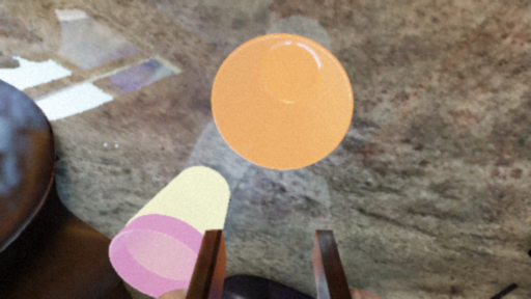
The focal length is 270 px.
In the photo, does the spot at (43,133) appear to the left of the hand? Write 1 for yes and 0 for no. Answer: 1
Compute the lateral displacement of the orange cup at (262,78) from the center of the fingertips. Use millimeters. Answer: left 3 mm
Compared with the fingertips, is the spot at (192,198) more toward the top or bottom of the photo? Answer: top
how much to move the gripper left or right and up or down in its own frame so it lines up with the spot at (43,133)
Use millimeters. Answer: left 230 mm and down 24 mm
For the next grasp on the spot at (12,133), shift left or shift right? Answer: left
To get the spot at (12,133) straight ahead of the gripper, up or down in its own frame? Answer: down
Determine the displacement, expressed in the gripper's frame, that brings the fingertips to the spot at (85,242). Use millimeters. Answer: left 231 mm, down 175 mm and forward 166 mm
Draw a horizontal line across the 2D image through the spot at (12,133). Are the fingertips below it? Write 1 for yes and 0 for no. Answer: 1
